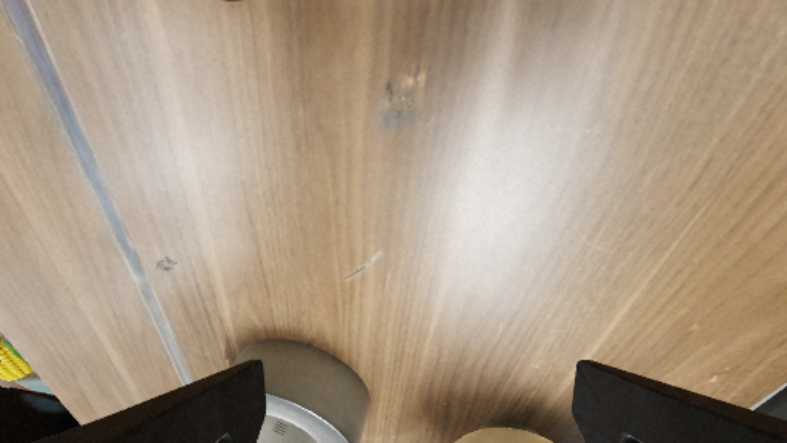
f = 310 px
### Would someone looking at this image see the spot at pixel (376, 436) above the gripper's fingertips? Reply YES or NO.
NO

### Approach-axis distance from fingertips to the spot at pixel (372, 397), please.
0.194 m

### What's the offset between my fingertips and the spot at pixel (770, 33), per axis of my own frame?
0.133 m right, 0.099 m up, 0.059 m forward

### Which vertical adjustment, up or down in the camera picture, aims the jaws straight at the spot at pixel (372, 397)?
down

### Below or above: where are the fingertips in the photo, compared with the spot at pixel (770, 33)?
below

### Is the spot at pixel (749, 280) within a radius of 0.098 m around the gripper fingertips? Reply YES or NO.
NO

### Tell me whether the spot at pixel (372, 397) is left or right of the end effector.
left

